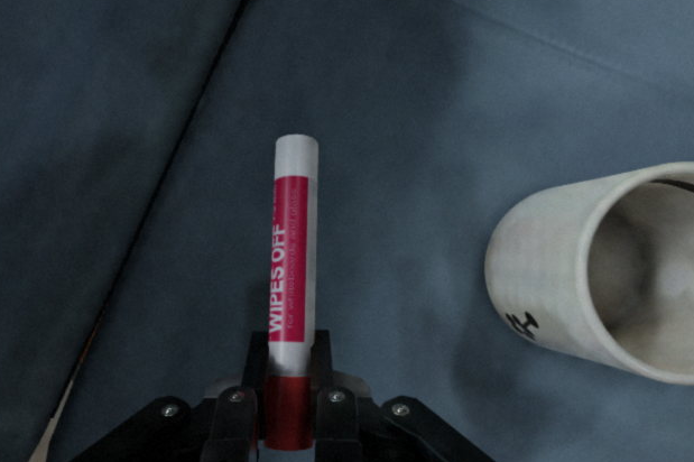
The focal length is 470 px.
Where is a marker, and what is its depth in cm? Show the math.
Location: (294, 191)
Edge pixels: (290, 376), (298, 134)
Span in pixels = sqrt((298 - 290)**2 + (376 - 134)**2) = 242 px
True span ~ 9.0 cm
Distance from the camera = focal length * true span / span in pixels = 470 * 9.0 / 242 = 17.5 cm
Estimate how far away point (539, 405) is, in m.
0.285
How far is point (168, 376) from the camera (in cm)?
29.1
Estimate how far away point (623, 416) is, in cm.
28.3
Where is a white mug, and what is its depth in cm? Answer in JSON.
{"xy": [610, 262], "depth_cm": 27.8}
